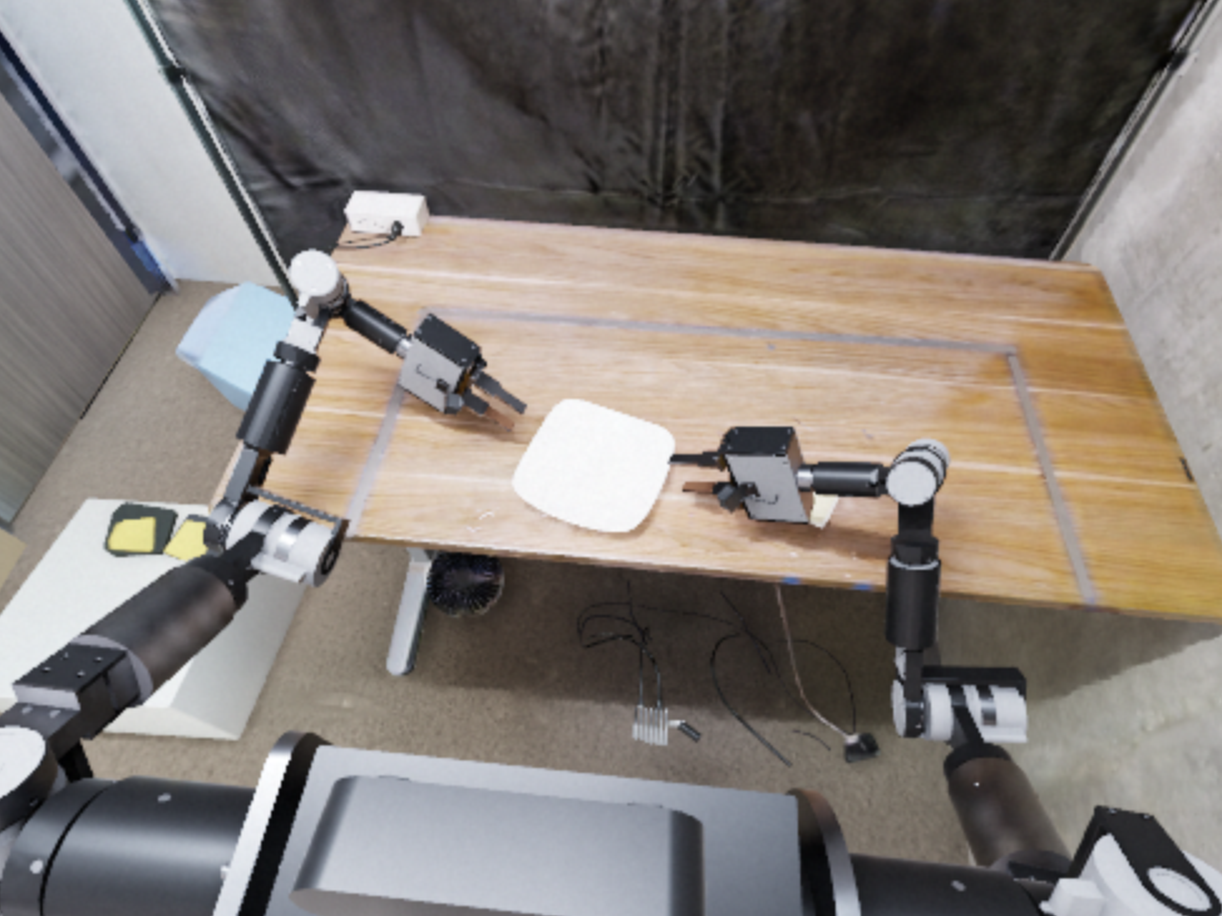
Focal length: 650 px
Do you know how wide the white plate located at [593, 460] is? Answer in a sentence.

In reality, the white plate located at [593, 460] is 0.21 m wide.

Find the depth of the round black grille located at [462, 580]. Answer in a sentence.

The camera is separated from the round black grille located at [462, 580] by 1.76 m.

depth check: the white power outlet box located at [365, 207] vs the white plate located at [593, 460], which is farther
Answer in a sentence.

Looking at the white power outlet box located at [365, 207] and the white plate located at [593, 460], the one further back is the white power outlet box.

